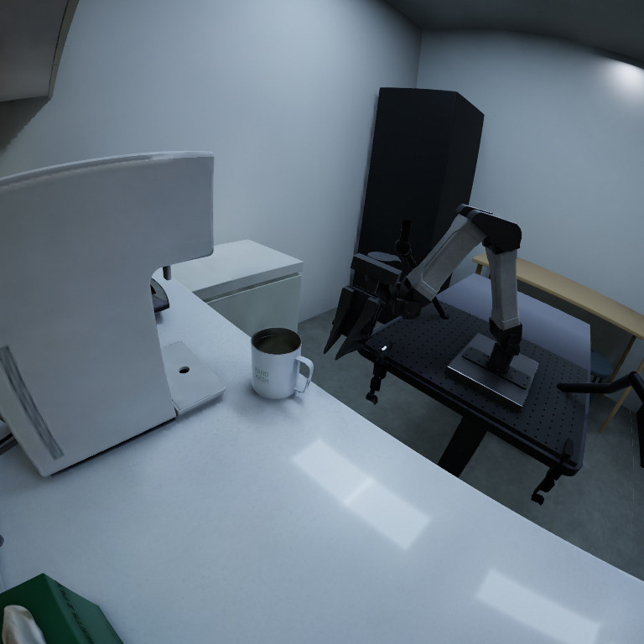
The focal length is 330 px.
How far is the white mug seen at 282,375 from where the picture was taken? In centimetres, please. That's 51.8 cm.
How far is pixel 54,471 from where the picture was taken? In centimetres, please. That's 31.5 cm.
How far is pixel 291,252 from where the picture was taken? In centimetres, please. That's 211.7 cm.
